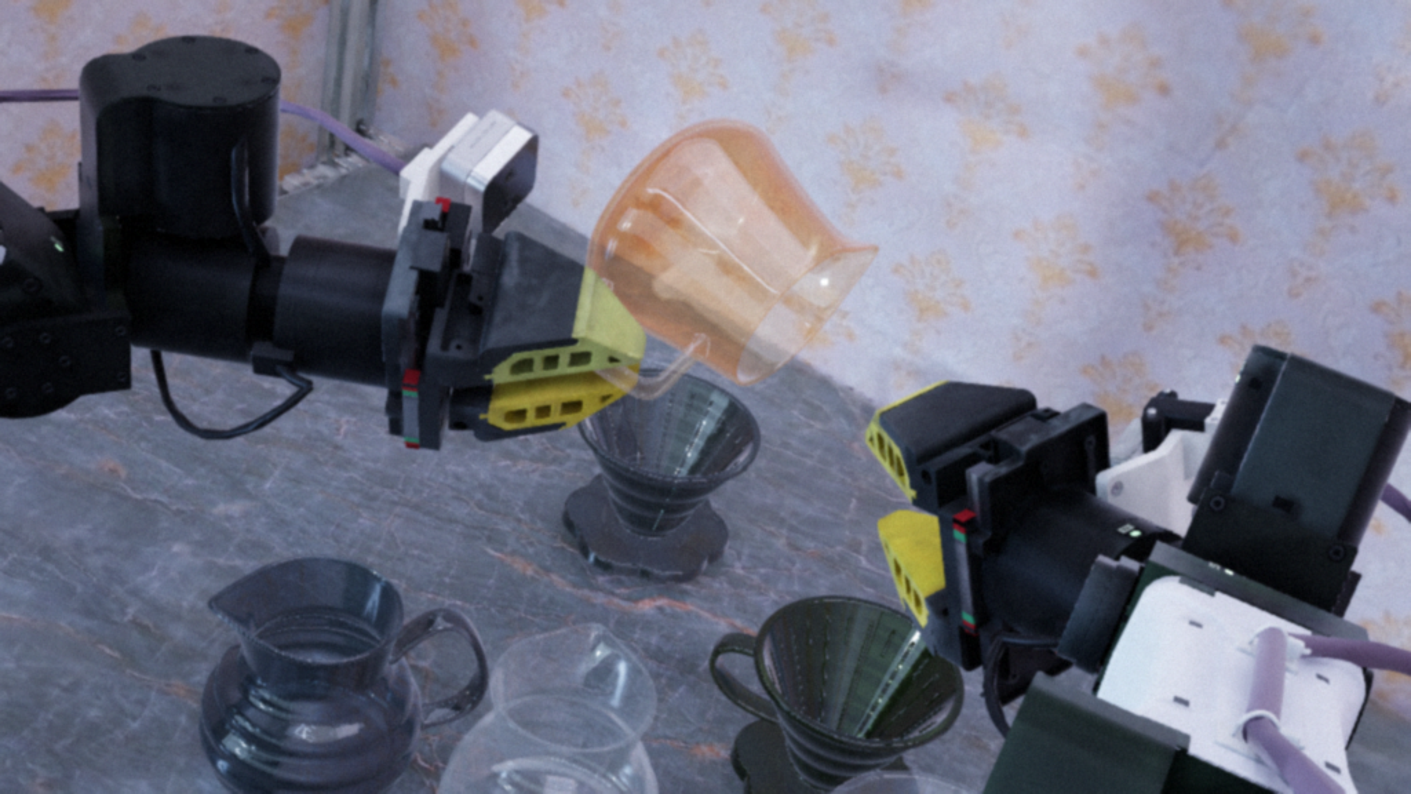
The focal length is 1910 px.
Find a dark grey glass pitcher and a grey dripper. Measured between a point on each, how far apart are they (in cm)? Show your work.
Dark grey glass pitcher: at (312, 656), depth ≈ 96.2 cm
Grey dripper: at (695, 422), depth ≈ 111.3 cm
Offset in the image plane ≈ 22.5 cm
Depth offset = 111.3 − 96.2 = 15.1 cm
Distance = √(offset in the image plane² + depth offset²) = √(22.5² + 15.1²) = 27.1 cm
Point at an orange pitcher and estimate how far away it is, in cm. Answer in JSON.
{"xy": [666, 246], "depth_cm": 76.9}
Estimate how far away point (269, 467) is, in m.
1.103
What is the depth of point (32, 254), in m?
0.712
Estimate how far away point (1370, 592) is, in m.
1.121
